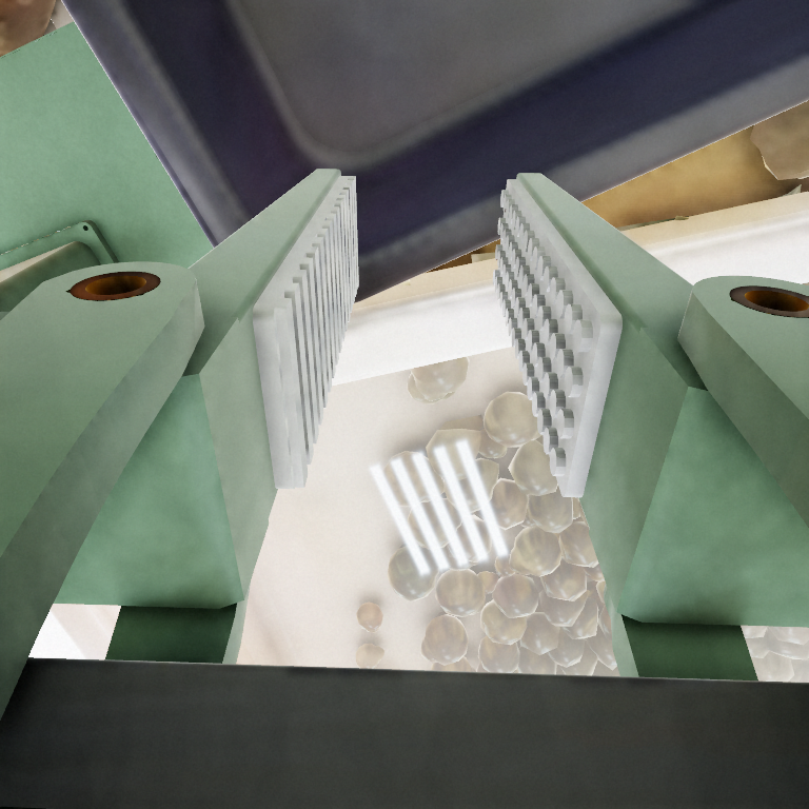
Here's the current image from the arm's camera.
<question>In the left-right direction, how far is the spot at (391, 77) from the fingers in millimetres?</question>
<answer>12 mm left</answer>
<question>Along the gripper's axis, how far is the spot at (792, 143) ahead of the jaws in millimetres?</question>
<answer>Around 107 mm</answer>
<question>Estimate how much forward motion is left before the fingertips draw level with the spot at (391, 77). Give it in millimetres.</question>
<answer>Around 112 mm</answer>
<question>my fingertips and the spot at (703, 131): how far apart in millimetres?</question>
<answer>Around 102 mm</answer>
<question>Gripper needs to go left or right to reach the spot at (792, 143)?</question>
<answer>Right</answer>
